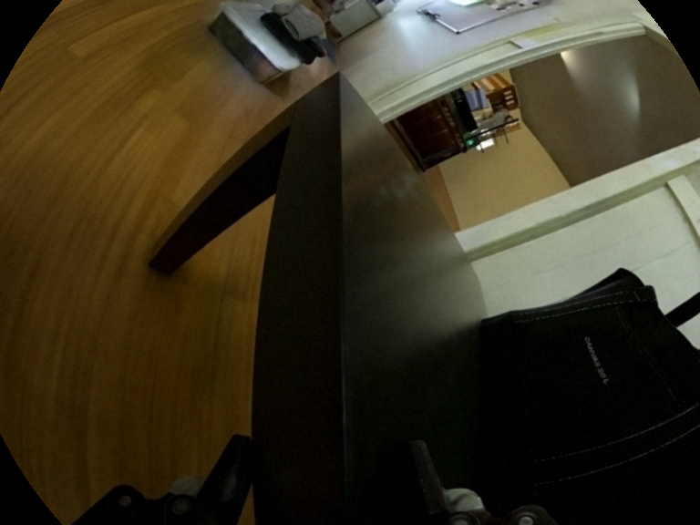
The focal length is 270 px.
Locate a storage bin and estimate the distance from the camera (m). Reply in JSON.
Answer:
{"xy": [236, 48], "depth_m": 0.729}

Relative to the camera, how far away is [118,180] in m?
0.365

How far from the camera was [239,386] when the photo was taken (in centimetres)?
47.3

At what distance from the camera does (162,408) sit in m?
0.327

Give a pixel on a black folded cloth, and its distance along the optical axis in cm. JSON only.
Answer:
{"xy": [298, 47], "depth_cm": 88.0}

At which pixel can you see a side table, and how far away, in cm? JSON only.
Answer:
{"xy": [365, 386], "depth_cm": 8.5}

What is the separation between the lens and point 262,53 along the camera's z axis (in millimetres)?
738

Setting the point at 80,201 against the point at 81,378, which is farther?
the point at 80,201

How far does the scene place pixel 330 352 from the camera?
85 millimetres

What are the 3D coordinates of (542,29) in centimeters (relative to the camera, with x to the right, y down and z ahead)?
(102.8, -124.2, 76.8)

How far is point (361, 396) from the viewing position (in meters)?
0.081

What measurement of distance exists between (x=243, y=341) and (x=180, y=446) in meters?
0.261

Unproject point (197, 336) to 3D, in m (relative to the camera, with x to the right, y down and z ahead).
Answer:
(-0.289, 0.140, 0.438)

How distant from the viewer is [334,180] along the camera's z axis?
0.402 feet

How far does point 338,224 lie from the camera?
10.8 centimetres

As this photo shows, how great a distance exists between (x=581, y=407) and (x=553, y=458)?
62mm

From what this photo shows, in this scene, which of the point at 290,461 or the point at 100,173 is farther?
the point at 100,173

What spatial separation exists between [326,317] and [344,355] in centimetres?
1.5

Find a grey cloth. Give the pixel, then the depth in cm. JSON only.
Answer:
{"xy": [301, 15], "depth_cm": 86.6}

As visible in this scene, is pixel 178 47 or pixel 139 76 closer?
pixel 139 76

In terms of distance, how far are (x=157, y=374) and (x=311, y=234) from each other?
43.4 centimetres
